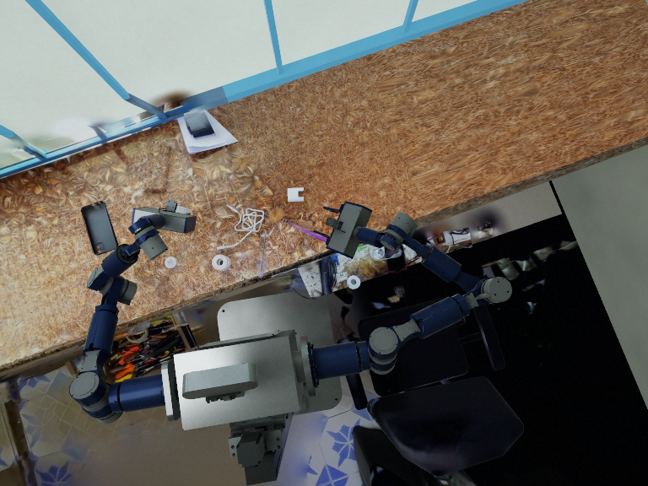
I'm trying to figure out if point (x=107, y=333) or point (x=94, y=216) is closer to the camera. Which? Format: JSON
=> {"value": "point (x=107, y=333)"}
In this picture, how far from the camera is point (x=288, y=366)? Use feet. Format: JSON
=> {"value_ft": 3.8}
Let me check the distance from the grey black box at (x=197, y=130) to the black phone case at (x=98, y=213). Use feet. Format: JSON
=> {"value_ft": 1.4}
